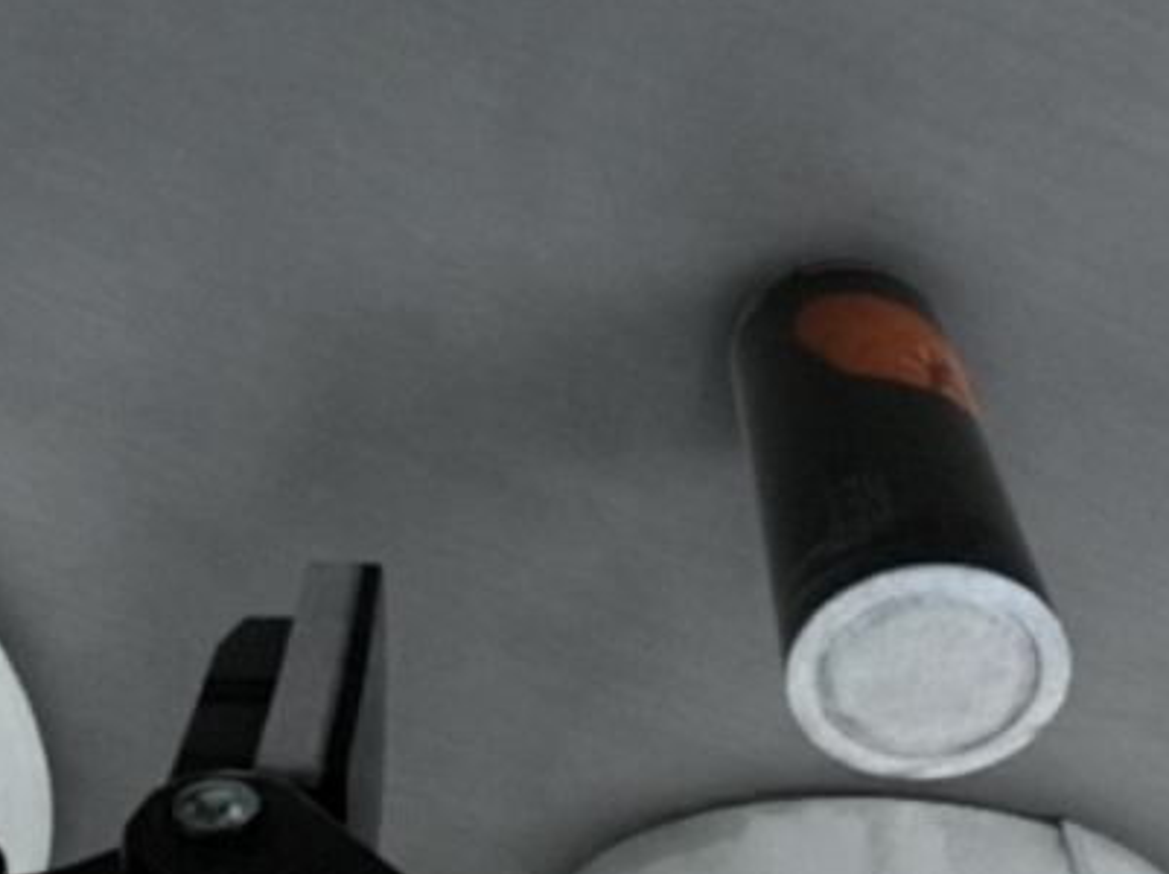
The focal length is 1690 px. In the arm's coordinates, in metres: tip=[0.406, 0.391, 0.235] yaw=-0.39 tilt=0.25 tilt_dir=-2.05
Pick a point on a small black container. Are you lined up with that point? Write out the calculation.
Small black container: pixel (884, 441)
Where the gripper would land: (708, 27)
Gap right in the picture ≈ 0.025 m
Gap up in the picture ≈ -0.045 m
Picture right, in the arm's axes = (cos(yaw), sin(yaw)) = (cos(-0.39), sin(-0.39)) = (0.925, -0.380)
Picture up, in the arm's axes = (-sin(yaw), cos(yaw)) = (0.380, 0.925)
Move = gap right × picture right + gap up × picture up = 0.025 × (0.925, -0.380) + (-0.045) × (0.380, 0.925) = (0.006, -0.051) m
New position = tip + move = (0.406, 0.391) + (0.006, -0.051) = (0.412, 0.340) m
Distance to move = √(0.006² + (-0.051)²) = 0.051 m
Lined up (within 0.02 m)? 0.051 ≥ 0.02, so no
